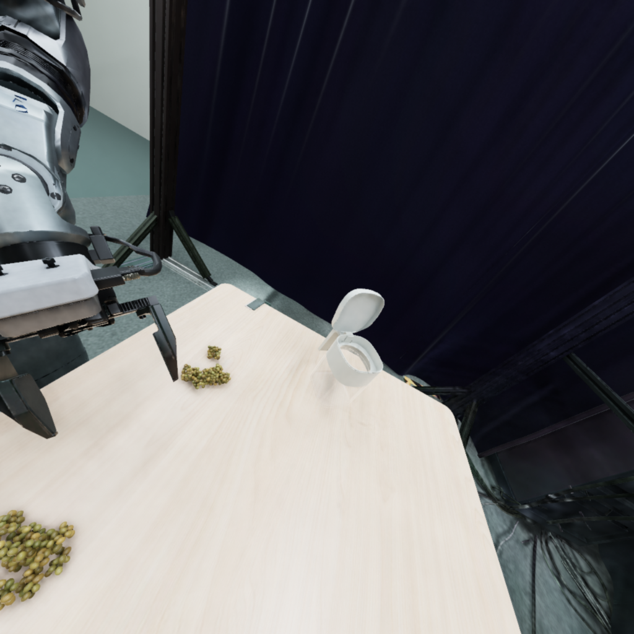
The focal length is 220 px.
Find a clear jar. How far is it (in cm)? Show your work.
Position in the image: (330, 379)
Endpoints: (326, 407), (380, 295)
Apparent span = √((380 - 326)² + (407 - 295)²) = 124 px
True span ≈ 20.0 cm
Depth = focal length · true span / apparent span = 220 · 20.0 / 124 = 35.5 cm
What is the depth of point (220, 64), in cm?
119.4
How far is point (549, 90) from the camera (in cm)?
90.8
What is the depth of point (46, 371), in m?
0.289
